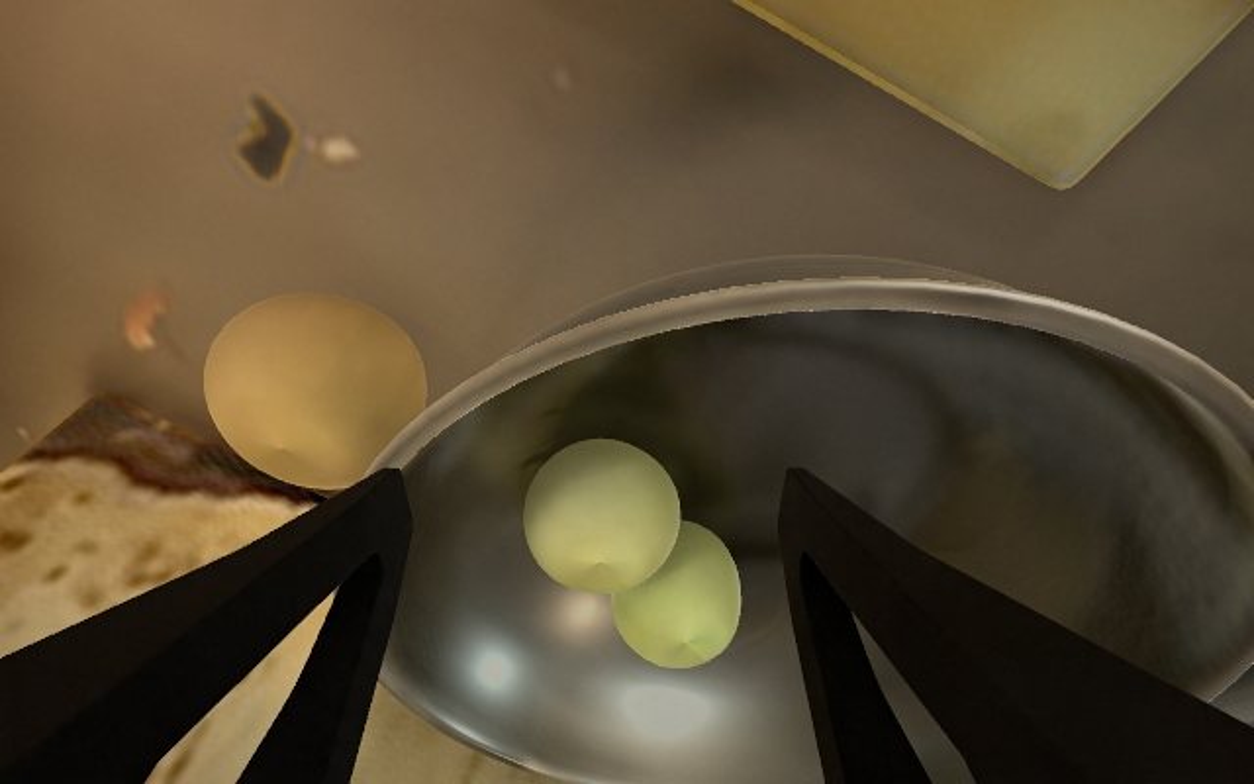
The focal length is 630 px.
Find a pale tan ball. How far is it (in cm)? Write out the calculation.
Position in the image: (267, 387)
Endpoints: (243, 457), (376, 311)
Size in the image = sqrt((376 - 243)^2 + (457 - 311)^2) = 197 px
Physical size: about 6.0 cm
Distance = focal length * physical size / size in the image = 630 * 6.0 / 197 = 19.2 cm
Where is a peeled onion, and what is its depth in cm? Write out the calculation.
Position in the image: (618, 500)
Endpoints: (523, 516), (679, 516)
Size in the image = 679 - 523 = 156 px
Physical size: about 5.5 cm
Distance = focal length * physical size / size in the image = 630 * 5.5 / 156 = 22.2 cm
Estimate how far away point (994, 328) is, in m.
0.17
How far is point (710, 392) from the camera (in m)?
0.23
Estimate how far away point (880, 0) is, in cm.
13.8
